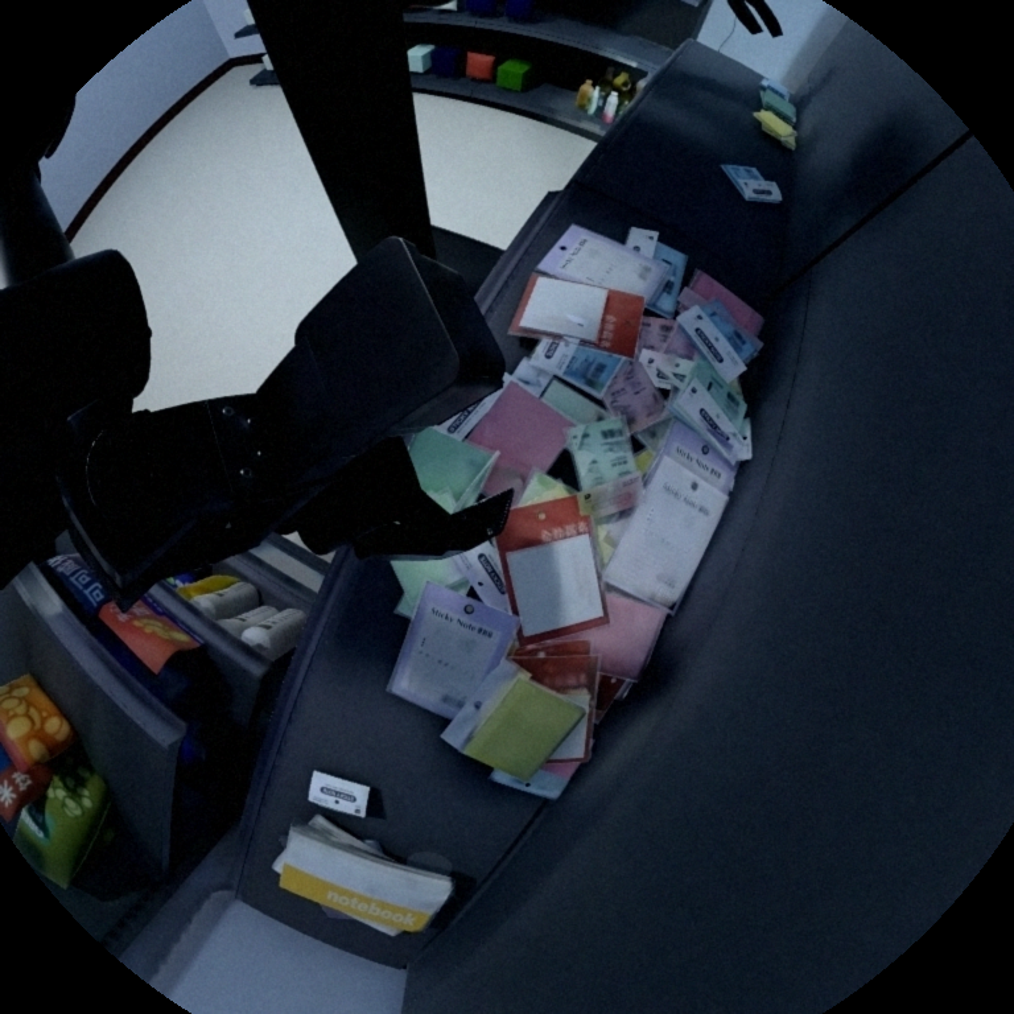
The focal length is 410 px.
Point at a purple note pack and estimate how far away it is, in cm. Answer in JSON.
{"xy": [452, 635], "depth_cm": 36.3}
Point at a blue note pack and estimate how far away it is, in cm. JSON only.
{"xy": [747, 184], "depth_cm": 42.1}
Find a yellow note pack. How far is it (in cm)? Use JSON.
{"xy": [493, 737], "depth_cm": 35.3}
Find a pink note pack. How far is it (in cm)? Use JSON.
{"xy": [625, 642], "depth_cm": 37.2}
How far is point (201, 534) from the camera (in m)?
0.129
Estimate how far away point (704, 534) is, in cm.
37.7
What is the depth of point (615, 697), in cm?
38.3
